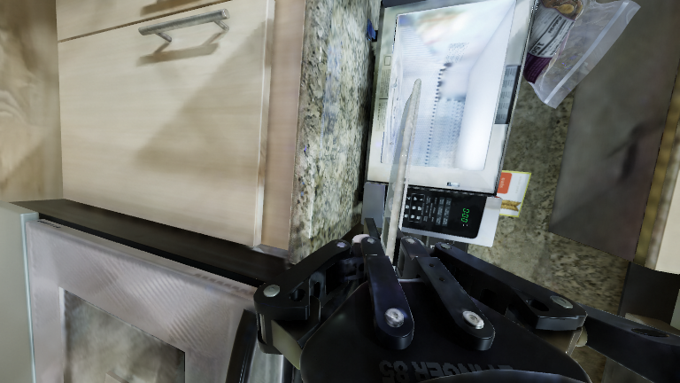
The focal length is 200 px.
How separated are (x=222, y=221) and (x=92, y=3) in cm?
59.6

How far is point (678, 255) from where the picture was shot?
362mm

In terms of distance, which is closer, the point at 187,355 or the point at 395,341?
the point at 395,341

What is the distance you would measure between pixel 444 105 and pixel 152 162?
80.2cm

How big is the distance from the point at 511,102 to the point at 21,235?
998mm

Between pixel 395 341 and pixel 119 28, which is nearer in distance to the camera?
pixel 395 341

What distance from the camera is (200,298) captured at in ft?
0.809

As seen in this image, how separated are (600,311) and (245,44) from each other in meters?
0.574

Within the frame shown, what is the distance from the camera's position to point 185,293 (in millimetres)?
255

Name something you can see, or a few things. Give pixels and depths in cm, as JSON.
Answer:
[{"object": "clear glass disc", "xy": [394, 208], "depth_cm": 12.3}, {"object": "door", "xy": [195, 122], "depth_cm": 36.2}]

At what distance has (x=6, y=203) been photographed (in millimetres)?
453

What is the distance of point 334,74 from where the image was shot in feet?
0.939

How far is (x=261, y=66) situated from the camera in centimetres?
30.9

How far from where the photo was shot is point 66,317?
1.195 ft

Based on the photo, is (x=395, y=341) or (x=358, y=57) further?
(x=358, y=57)

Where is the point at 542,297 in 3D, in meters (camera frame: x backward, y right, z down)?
(-0.080, 0.082, 0.043)

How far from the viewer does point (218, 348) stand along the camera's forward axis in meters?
0.242

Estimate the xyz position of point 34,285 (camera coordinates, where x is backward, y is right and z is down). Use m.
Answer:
(-0.403, -0.625, 0.191)
